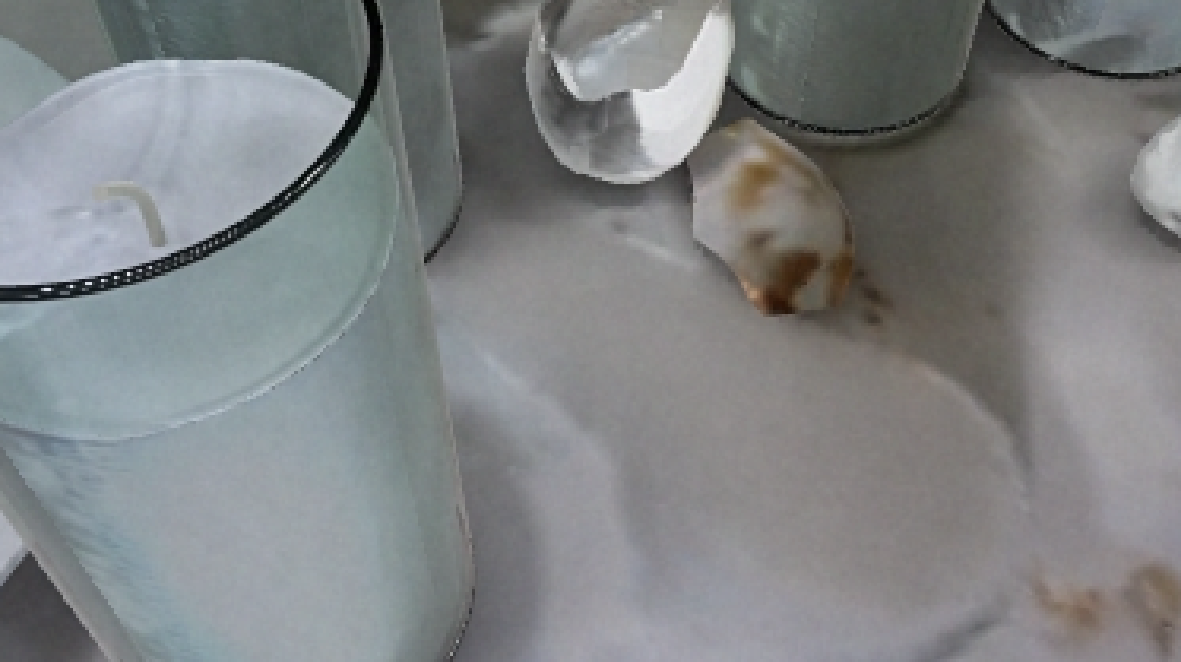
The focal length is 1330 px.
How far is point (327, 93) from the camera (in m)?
0.194
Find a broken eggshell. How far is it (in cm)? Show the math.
Position in the image: (612, 49)
Edge pixels: (525, 85), (725, 78)
Apparent span = √((725 - 525)² + (85 - 78)²) = 200 px
True span ≈ 4.7 cm
Depth = focal length × true span / apparent span = 1330 × 4.7 / 200 = 31.3 cm
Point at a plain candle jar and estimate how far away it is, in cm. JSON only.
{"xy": [131, 305], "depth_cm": 13.7}
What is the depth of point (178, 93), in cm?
19.8
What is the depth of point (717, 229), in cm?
31.9
